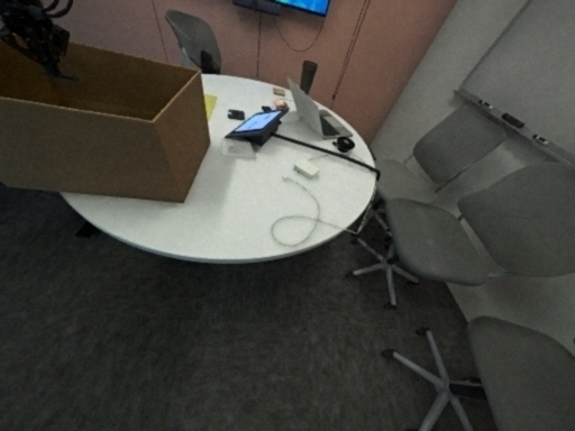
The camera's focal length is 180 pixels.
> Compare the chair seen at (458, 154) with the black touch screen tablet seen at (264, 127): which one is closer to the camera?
the black touch screen tablet
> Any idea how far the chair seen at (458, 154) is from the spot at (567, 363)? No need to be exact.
109 cm
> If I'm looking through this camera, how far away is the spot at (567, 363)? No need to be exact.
69 cm
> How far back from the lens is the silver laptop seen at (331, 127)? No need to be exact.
107 cm
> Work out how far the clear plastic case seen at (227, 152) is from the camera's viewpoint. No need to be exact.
76 cm
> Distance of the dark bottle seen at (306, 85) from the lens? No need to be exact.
115 cm
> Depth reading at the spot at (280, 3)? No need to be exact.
149 cm
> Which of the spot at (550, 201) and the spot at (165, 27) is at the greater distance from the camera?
the spot at (165, 27)
